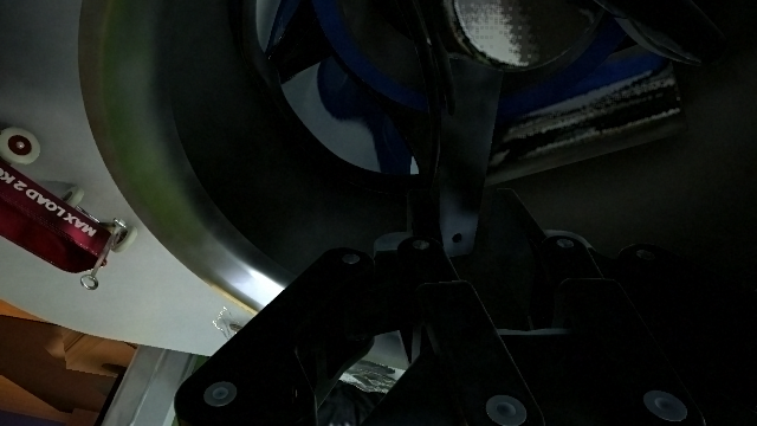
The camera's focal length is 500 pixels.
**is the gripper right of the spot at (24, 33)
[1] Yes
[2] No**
1

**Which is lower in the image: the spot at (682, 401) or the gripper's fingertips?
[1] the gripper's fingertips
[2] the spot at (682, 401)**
2

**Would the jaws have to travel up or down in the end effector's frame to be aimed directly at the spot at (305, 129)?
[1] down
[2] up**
2

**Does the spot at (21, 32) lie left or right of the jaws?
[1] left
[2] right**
1

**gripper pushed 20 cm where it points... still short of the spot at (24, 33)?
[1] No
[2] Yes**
1

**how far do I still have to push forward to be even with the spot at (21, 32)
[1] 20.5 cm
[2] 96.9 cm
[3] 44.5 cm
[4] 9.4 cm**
4

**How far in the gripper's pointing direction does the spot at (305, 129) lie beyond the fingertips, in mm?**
15 mm

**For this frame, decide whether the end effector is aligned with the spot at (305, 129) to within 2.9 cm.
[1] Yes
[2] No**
2

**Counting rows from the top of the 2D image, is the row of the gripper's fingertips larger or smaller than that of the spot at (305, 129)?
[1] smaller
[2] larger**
2

